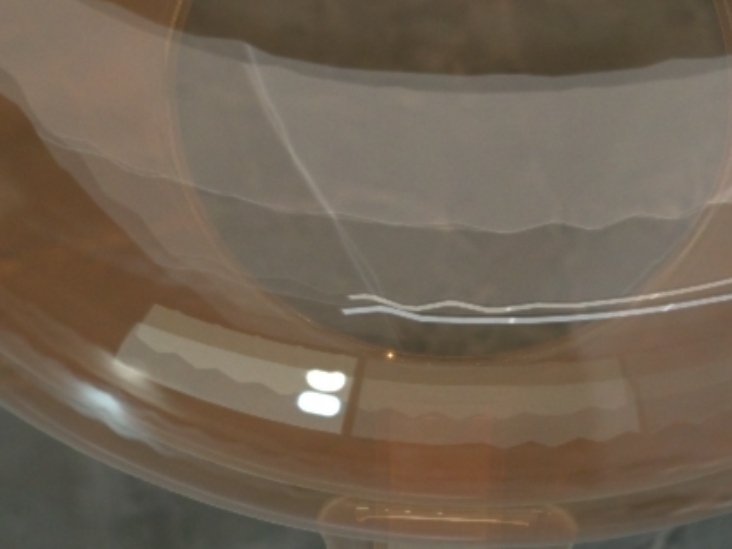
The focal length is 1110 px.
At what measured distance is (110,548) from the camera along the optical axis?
13.1cm

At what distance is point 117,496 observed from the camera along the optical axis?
0.432 feet

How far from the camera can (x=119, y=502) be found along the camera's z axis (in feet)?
0.431

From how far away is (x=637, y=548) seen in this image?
0.418 feet

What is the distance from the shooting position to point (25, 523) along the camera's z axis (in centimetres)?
13.2

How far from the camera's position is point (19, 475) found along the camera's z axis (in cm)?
13.3

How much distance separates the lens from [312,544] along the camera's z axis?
0.129 m

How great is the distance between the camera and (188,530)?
0.130 metres

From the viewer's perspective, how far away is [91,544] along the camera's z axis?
0.429 feet

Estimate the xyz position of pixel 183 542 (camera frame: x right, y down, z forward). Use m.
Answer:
(-0.021, 0.031, 0.130)
